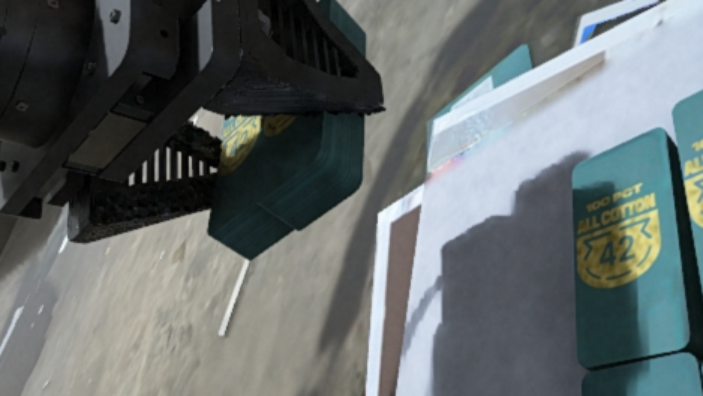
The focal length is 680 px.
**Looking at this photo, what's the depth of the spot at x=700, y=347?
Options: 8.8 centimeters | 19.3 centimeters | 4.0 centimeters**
19.3 centimeters

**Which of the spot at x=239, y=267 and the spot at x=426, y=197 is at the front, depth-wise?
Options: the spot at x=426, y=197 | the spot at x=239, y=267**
the spot at x=426, y=197

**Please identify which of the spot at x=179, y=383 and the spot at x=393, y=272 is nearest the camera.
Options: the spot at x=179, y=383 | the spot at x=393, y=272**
the spot at x=393, y=272

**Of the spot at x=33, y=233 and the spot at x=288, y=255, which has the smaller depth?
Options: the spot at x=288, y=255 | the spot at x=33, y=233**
the spot at x=288, y=255

